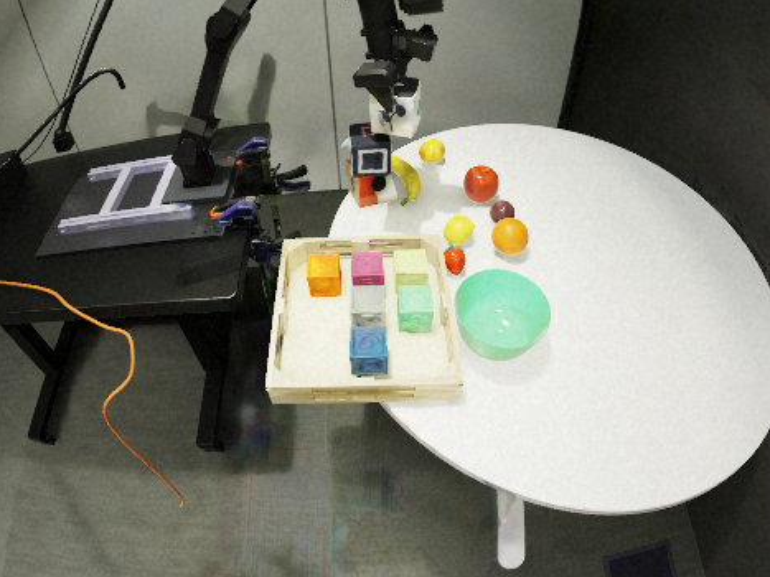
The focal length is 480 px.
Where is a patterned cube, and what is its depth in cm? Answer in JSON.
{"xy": [371, 157], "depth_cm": 87.1}
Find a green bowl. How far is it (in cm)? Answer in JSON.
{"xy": [515, 322], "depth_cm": 77.0}
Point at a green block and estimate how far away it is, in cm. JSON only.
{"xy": [422, 314], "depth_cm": 73.9}
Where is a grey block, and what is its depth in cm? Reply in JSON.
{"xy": [361, 299], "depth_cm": 75.0}
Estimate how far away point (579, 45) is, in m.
1.597
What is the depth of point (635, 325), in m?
0.771
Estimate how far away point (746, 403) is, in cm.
65.7
